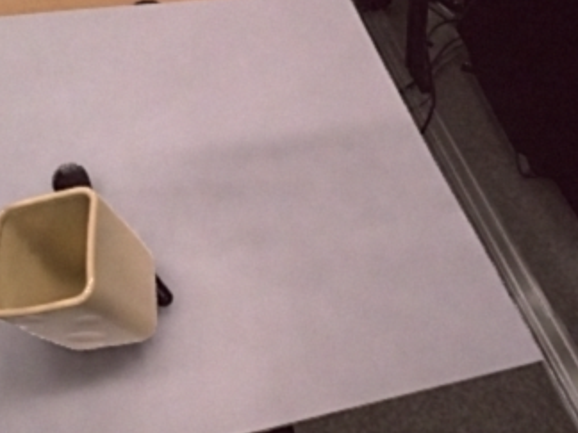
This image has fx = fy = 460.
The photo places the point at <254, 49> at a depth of 56 cm.
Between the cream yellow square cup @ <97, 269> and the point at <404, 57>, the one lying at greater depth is the point at <404, 57>.
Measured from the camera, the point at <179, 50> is 53 cm away.
